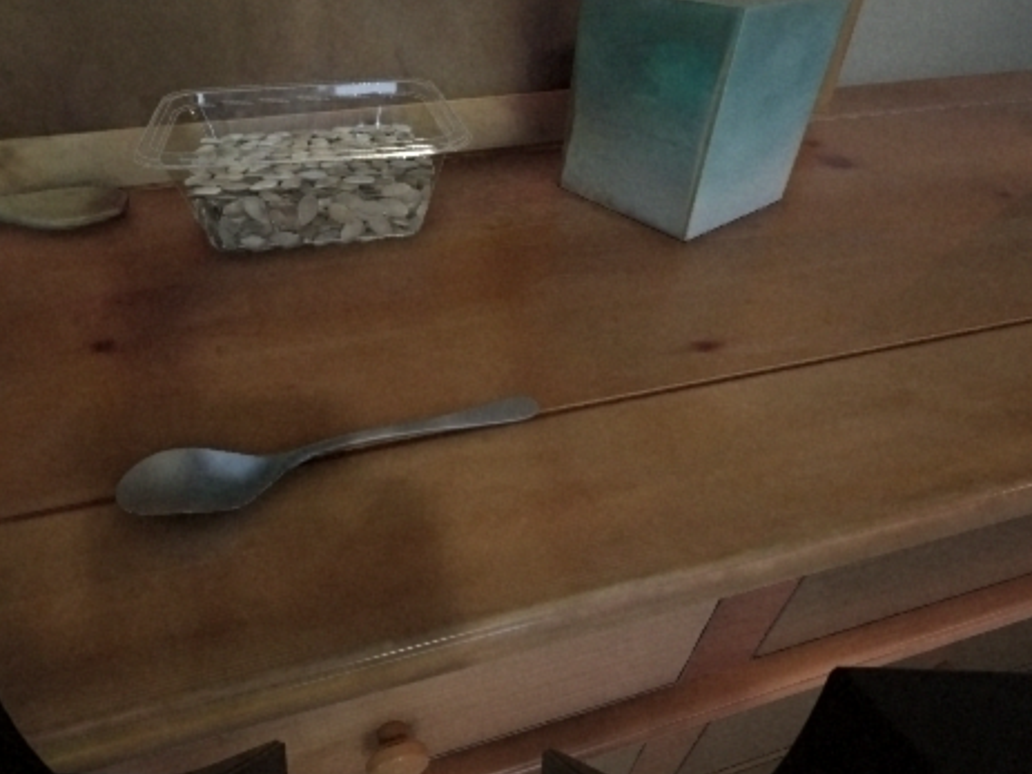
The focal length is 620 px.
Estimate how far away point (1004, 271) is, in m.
0.36
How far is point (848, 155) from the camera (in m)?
0.52
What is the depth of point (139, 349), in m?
0.31
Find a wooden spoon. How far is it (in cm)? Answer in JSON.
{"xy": [92, 210], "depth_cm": 42.7}
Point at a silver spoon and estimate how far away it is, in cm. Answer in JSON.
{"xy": [226, 482], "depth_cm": 23.7}
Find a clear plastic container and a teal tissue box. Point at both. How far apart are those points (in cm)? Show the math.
Clear plastic container: pixel (241, 175), depth ~ 34.6 cm
Teal tissue box: pixel (701, 155), depth ~ 36.1 cm
Gap in the image plane ~ 26.5 cm
Depth gap = 36.1 - 34.6 = 1.5 cm
Distance = sqrt(gap in the image plane**2 + depth gap**2) = sqrt(26.5**2 + 1.5**2) = 26.5 cm
